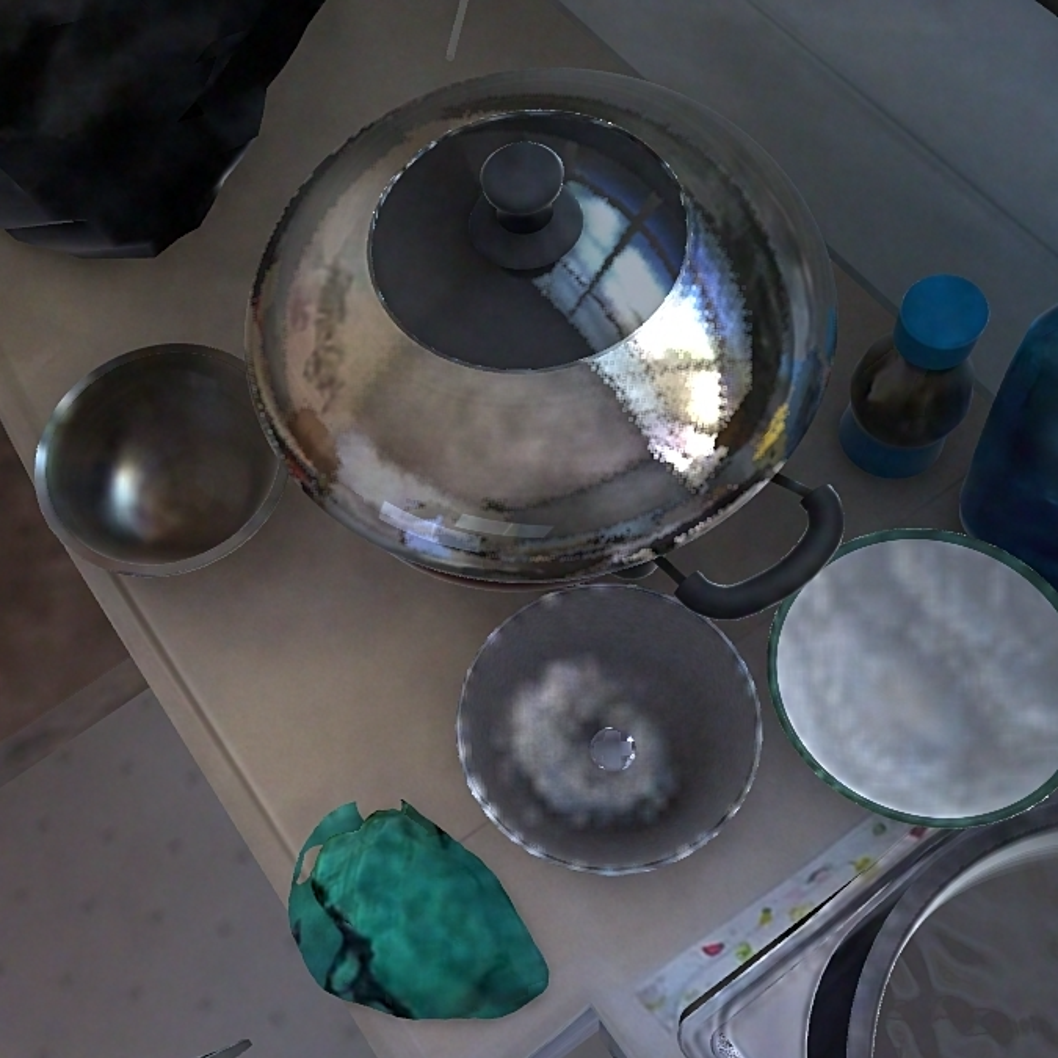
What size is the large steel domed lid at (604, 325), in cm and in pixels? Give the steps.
Actual size ≈ 32.9 cm
Opposite edges: (244, 325), (838, 325)
Apparent size = 838 − 244 = 594 px
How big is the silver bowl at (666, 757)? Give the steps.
Actual size ≈ 18.5 cm
Opposite edges: (456, 728), (761, 728)
Apparent size = 761 − 456 = 305 px
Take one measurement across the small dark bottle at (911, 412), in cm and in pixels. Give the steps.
Actual size ≈ 7.0 cm
Opposite edges: (849, 392), (955, 427)
Apparent size = √((955 − 849)² + (427 − 392)²) = 112 px
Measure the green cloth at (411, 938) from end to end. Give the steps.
Actual size ≈ 15.4 cm
Opposite edges: (334, 810), (459, 1018)
Apparent size = √((459 − 334)² + (1018 − 810)²) = 243 px
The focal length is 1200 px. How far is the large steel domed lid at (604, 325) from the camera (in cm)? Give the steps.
Depth = focal length × actual size / apparent size = 1200 × 32.9 / 594 = 66.5 cm
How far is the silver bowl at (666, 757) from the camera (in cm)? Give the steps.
Depth = focal length × actual size / apparent size = 1200 × 18.5 / 305 = 72.8 cm
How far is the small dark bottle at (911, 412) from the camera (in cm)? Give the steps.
Depth = focal length × actual size / apparent size = 1200 × 7.0 / 112 = 75.0 cm
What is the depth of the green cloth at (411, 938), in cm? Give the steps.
Depth = focal length × actual size / apparent size = 1200 × 15.4 / 243 = 76.0 cm
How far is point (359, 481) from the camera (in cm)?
63.8
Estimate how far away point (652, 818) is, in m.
0.758
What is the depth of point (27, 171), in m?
0.894
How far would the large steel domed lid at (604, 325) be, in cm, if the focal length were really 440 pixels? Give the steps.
Depth = focal length × actual size / apparent size = 440 × 32.9 / 594 = 24.4 cm
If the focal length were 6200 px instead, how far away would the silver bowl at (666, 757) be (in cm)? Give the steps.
Depth = focal length × actual size / apparent size = 6200 × 18.5 / 305 = 376.1 cm
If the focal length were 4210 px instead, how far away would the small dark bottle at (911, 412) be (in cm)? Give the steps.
Depth = focal length × actual size / apparent size = 4210 × 7.0 / 112 = 263.1 cm
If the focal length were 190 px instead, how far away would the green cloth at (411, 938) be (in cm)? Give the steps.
Depth = focal length × actual size / apparent size = 190 × 15.4 / 243 = 12.0 cm
